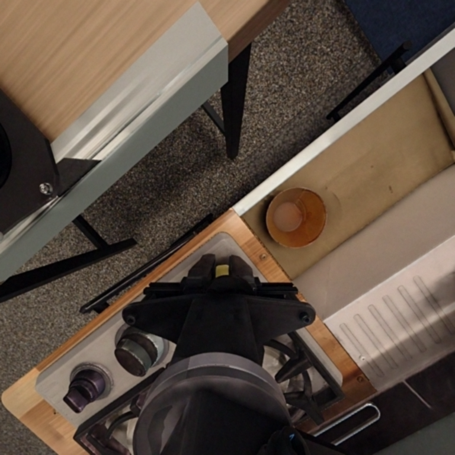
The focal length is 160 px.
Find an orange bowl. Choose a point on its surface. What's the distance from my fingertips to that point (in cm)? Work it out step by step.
Where the fingertips would meet: pixel (222, 268), depth ≈ 14.6 cm
Orange bowl: pixel (305, 207), depth ≈ 23.8 cm
Ahead = object depth - fingertip depth = 23.8 - 14.6 = 9.2 cm
Right of the fingertips ≈ 12.4 cm
Down from the fingertips ≈ -6.8 cm
Straight-line distance = √(ahead² + right² + down²) = √(9.2² + 12.4² + (-6.8)²) = 16.9 cm
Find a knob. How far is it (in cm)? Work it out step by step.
Location: (84, 380)
Edge pixels: (72, 378), (94, 400)
Apparent size = √((94 - 72)² + (400 - 378)²) = 31 px
Real size ≈ 3.3 cm
Distance from the camera = focal length · real size / apparent size = 160 · 3.3 / 31 = 17.0 cm
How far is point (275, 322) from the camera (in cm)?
8.3
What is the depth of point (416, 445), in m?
0.126
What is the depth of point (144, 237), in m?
0.713
